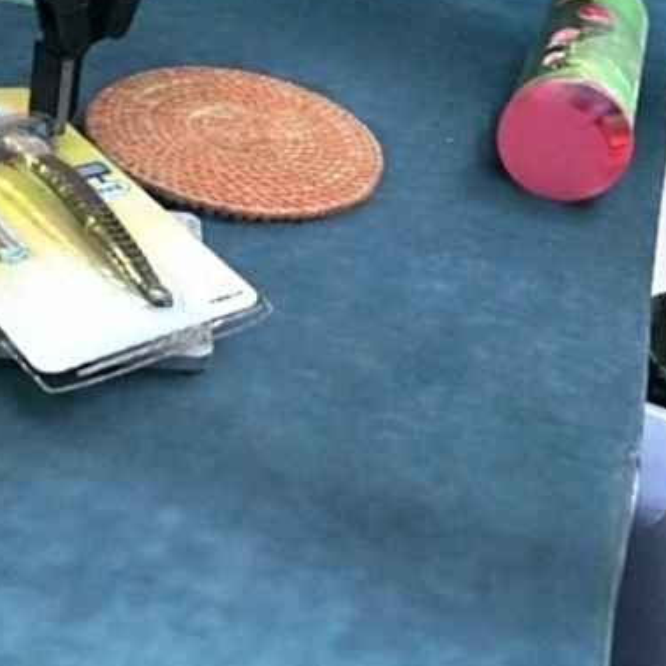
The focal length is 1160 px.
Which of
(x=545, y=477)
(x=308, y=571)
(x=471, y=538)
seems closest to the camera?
(x=308, y=571)

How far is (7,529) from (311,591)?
0.099m

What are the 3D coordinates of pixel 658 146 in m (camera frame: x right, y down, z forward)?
(0.199, -0.115, 0.716)

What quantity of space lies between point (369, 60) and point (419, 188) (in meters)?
0.164

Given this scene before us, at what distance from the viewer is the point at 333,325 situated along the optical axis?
1.643 feet

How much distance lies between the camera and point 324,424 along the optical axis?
17.68 inches

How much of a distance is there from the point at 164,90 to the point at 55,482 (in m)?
0.300

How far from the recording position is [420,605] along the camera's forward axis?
1.273 ft

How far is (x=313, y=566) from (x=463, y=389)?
0.399ft

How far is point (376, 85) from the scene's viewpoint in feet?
2.337

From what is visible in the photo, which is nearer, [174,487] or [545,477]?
[174,487]

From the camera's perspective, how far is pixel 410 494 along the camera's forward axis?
1.404 feet

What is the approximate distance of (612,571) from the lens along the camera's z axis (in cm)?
41.8

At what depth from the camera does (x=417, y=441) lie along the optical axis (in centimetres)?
45.2

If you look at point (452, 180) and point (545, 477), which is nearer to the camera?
point (545, 477)

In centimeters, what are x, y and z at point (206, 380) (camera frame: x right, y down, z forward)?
(-4.9, 1.8, 45.6)

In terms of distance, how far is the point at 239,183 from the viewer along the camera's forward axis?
568 mm
